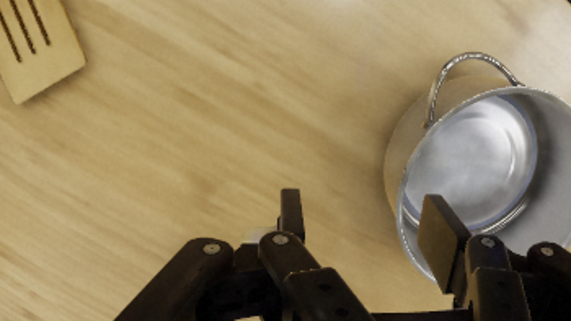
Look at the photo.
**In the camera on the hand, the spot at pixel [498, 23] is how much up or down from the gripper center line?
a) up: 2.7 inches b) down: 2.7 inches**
a) up: 2.7 inches

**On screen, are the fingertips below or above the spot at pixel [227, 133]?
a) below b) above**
a) below

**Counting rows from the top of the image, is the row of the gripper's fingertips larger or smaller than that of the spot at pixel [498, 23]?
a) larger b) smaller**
a) larger

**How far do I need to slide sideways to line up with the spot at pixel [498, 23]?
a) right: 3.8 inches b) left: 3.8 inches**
a) right: 3.8 inches

